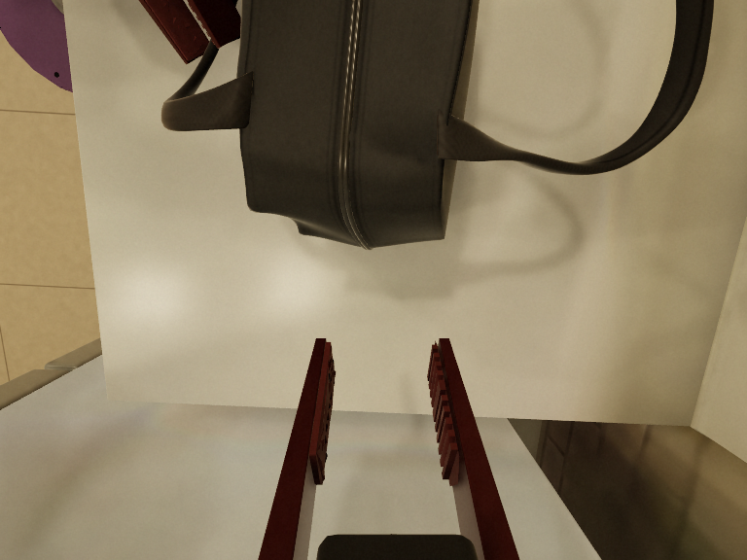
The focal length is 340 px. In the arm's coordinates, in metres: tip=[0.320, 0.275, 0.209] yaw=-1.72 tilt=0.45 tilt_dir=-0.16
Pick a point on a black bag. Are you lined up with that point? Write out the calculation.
Black bag: pixel (359, 71)
Where the gripper would land: (375, 272)
Offset right in the image ≈ -0.010 m
Offset up in the image ≈ 0.114 m
Image right, in the arm's axes = (cos(yaw), sin(yaw)) = (cos(-1.72), sin(-1.72)) = (-0.149, -0.989)
Image up, in the arm's axes = (-sin(yaw), cos(yaw)) = (0.989, -0.149)
Move = offset right × image right + offset up × image up = -0.010 × (-0.149, -0.989) + 0.114 × (0.989, -0.149) = (0.114, -0.007) m
Target = tip + move = (0.320, 0.275) + (0.114, -0.007) = (0.434, 0.268) m
Distance to move = √(0.114² + (-0.007)²) = 0.114 m
Lined up (within 0.02 m)? 0.114 ≥ 0.02, so no
